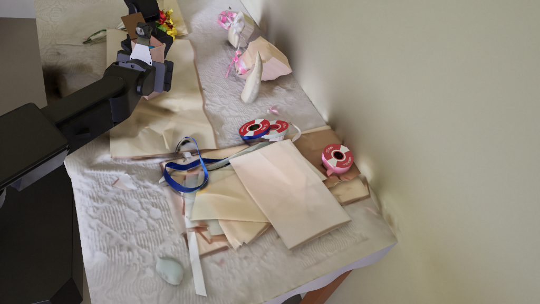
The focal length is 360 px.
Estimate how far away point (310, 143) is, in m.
1.07
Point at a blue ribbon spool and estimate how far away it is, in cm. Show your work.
Location: (261, 125)
Edges: (240, 134), (269, 124)
Size in pixels = sqrt((269 - 240)^2 + (134 - 124)^2) = 31 px
True size ≈ 9.2 cm
Depth = focal length * true size / size in pixels = 360 * 9.2 / 31 = 106.8 cm
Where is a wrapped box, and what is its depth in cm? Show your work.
Location: (241, 33)
Edges: (227, 35), (253, 22)
Size in pixels = sqrt((253 - 227)^2 + (35 - 22)^2) = 29 px
True size ≈ 11.5 cm
Depth = focal length * true size / size in pixels = 360 * 11.5 / 29 = 142.8 cm
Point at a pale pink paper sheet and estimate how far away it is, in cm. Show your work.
Location: (277, 190)
Edges: (264, 146), (319, 236)
Size in pixels = sqrt((319 - 264)^2 + (236 - 146)^2) = 105 px
True size ≈ 28.8 cm
Depth = focal length * true size / size in pixels = 360 * 28.8 / 105 = 98.7 cm
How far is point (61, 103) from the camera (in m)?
0.57
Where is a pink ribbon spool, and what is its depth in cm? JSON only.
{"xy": [344, 166], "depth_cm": 100.0}
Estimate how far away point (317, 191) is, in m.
0.94
